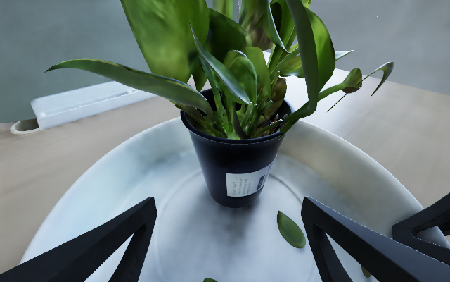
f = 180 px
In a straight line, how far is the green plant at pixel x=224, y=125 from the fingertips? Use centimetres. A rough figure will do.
about 7 centimetres
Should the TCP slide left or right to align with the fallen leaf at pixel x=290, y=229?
right
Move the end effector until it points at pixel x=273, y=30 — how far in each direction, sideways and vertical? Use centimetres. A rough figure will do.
right: 3 centimetres, up: 10 centimetres
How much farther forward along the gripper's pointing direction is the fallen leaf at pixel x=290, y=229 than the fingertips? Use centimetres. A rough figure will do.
about 4 centimetres
